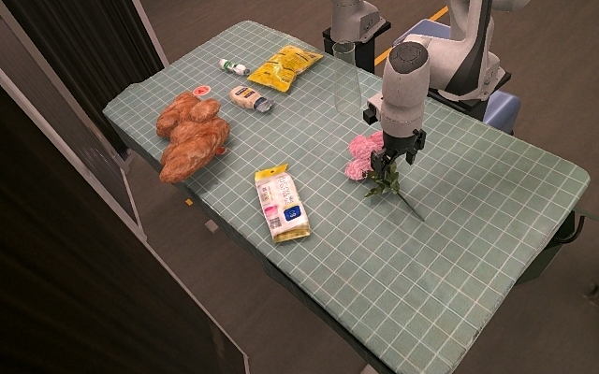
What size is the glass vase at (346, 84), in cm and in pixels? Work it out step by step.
True size ≈ 23.2 cm
Edges: (345, 40), (348, 116)
Apparent size = sqrt((348 - 345)^2 + (116 - 40)^2) = 76 px
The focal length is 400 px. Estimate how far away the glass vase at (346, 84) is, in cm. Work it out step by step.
Distance from the camera = focal length * true size / apparent size = 400 * 23.2 / 76 = 122.1 cm
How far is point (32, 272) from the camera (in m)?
0.503
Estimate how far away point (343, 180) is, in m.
1.117
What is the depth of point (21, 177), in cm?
53.2
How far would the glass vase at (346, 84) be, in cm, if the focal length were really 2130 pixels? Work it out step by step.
Distance from the camera = focal length * true size / apparent size = 2130 * 23.2 / 76 = 650.2 cm
